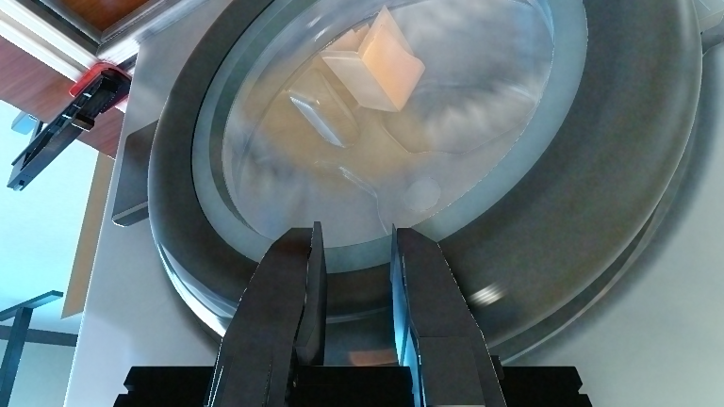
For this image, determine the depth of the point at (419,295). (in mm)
approx. 90 mm

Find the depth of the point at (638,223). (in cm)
approx. 11.3 cm

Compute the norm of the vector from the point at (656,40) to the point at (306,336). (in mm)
approx. 131 mm

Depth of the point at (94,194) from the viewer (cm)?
approx. 64.7 cm

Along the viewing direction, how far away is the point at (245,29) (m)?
approx. 0.233 m

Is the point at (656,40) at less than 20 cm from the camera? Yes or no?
yes

